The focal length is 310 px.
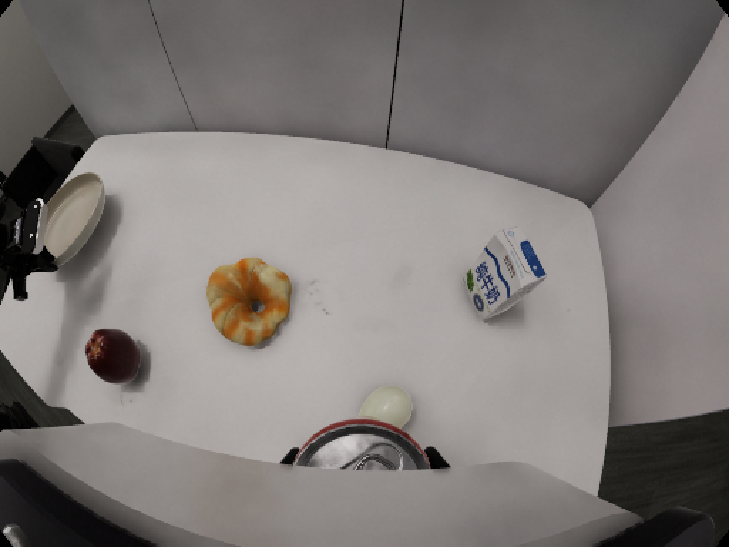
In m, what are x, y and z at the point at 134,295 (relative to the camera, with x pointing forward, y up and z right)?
(0.368, -0.033, -0.343)

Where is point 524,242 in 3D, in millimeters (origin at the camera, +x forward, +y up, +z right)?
(290, 32, 167)

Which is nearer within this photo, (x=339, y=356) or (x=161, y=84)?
(x=339, y=356)

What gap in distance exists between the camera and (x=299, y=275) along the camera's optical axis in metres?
0.387

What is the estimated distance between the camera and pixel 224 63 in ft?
1.257

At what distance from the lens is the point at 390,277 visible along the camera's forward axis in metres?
0.388

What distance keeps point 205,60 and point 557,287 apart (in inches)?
26.06

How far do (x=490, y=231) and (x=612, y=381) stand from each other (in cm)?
29.5

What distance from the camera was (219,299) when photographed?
32.5cm

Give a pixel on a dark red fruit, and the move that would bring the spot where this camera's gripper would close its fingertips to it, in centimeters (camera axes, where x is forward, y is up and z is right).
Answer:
[118, 362], offset (14.0, -1.1, -29.3)

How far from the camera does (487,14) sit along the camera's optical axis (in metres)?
0.250

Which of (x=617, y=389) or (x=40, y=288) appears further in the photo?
(x=40, y=288)

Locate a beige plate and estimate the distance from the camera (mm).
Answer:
[77,225], 384 mm

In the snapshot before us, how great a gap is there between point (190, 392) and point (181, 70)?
529 mm

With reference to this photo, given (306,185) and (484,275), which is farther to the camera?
(306,185)

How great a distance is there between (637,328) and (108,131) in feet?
3.798

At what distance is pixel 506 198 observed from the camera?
45.2cm

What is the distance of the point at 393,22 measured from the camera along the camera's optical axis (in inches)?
11.53

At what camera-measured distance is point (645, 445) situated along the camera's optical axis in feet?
2.791
